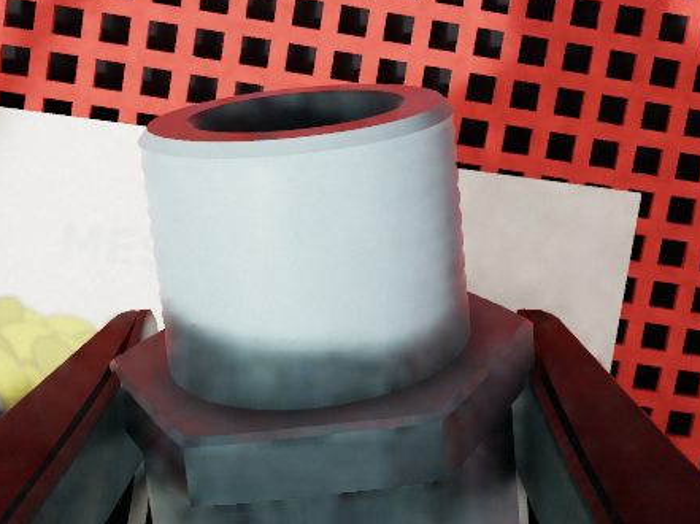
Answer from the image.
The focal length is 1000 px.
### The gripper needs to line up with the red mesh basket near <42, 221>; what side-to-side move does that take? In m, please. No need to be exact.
0.05 metres to the left, approximately.

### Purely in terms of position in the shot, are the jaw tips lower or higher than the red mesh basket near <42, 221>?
The jaw tips are lower in the shot.

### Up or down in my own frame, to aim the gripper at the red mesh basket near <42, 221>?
Move down.

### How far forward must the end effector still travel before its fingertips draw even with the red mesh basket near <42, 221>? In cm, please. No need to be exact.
It's 7 centimetres.

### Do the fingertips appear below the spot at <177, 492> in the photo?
No.

